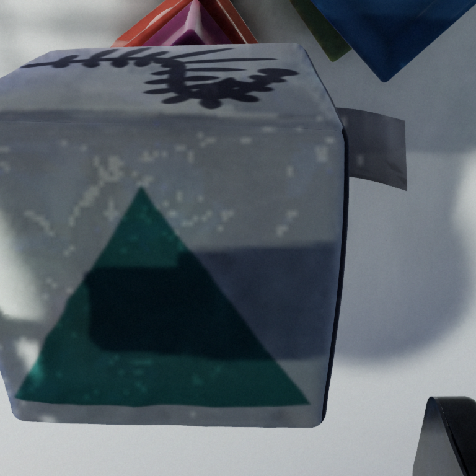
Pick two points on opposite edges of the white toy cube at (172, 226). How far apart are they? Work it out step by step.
Real size ≈ 9.3 cm
Edges: (169, 45), (176, 425)
Apparent size = √((176 − 169)² + (425 − 45)²) = 380 px
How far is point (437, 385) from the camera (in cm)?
39.2
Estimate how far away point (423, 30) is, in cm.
18.2
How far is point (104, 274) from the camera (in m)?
0.127
